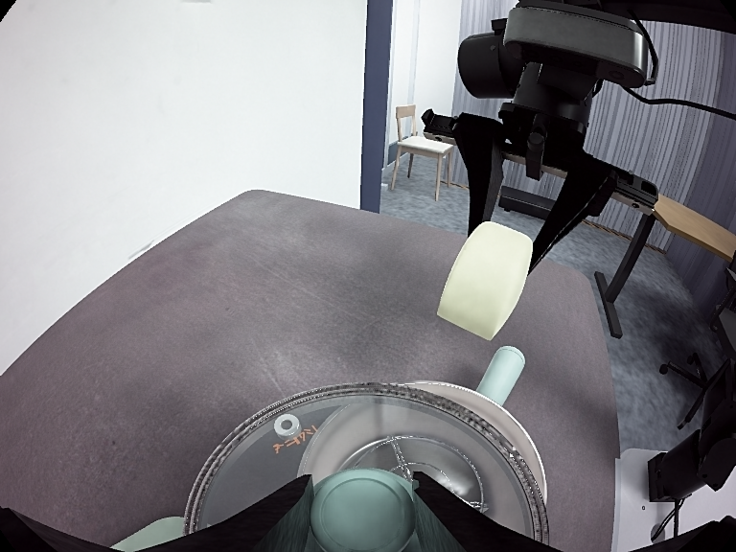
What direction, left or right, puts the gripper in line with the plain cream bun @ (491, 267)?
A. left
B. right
B
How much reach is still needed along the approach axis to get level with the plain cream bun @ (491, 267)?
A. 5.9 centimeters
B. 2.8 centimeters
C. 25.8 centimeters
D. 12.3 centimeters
A
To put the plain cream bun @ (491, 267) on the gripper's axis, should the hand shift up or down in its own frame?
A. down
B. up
B
